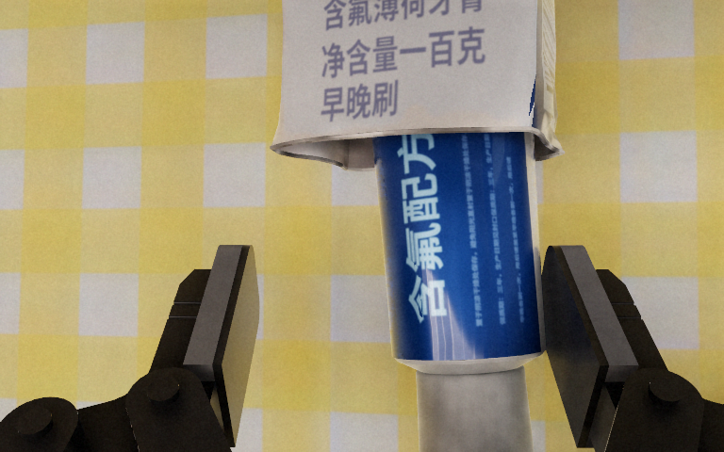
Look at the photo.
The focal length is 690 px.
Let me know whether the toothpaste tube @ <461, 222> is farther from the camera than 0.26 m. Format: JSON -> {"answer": false}
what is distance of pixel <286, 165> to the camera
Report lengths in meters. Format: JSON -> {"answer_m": 0.285}
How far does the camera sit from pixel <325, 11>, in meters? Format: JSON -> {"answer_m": 0.141}
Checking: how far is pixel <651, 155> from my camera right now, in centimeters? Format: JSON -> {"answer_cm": 25.9}
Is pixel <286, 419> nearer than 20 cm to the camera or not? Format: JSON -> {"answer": false}
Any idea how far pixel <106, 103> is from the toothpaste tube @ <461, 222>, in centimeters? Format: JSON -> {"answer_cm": 21.6}
